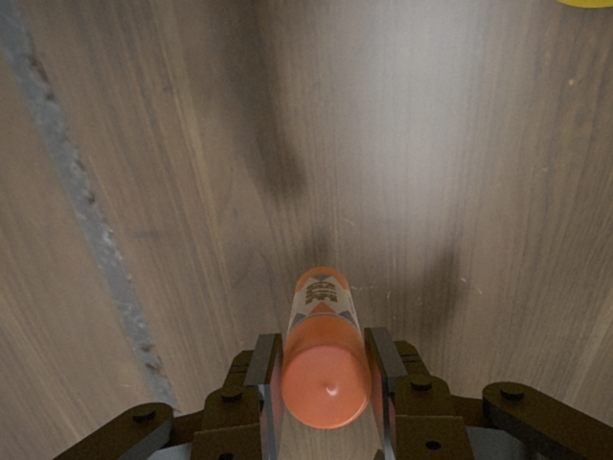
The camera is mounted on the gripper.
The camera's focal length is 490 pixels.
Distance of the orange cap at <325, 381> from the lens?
Somewhere near 14 centimetres.

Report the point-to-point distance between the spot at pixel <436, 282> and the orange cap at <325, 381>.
My estimate is 22 centimetres.

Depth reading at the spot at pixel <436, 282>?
Maybe 35 centimetres.

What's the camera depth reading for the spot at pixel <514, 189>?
Maybe 30 centimetres.

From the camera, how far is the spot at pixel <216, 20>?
Maybe 24 centimetres.

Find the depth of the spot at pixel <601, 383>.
Close to 42 centimetres.

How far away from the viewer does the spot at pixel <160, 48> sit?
Roughly 25 centimetres.

